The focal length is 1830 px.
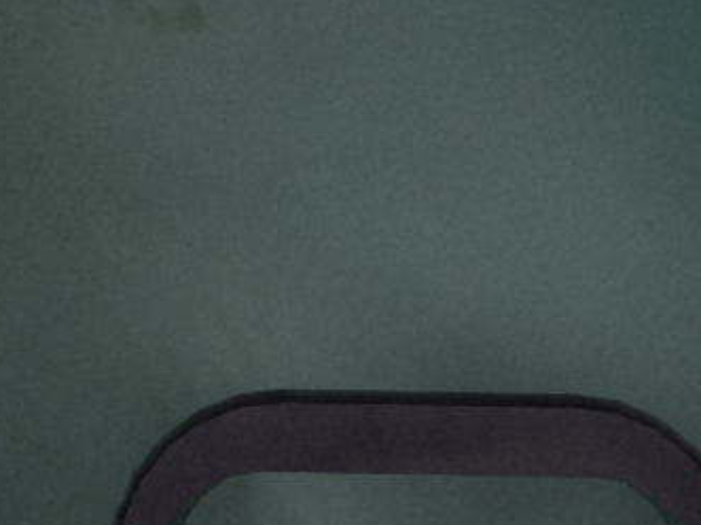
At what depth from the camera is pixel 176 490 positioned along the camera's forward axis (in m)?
0.11

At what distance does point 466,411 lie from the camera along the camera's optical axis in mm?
113

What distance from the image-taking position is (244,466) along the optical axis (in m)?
0.11

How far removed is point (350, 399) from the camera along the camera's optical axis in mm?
114

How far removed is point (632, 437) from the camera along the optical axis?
0.370 ft

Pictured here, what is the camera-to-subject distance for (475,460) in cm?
11.3

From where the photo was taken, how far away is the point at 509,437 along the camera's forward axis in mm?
113

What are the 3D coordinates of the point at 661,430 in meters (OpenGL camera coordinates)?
(0.019, -0.011, -0.113)

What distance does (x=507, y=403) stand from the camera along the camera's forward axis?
114 millimetres

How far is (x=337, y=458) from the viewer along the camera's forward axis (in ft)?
0.37
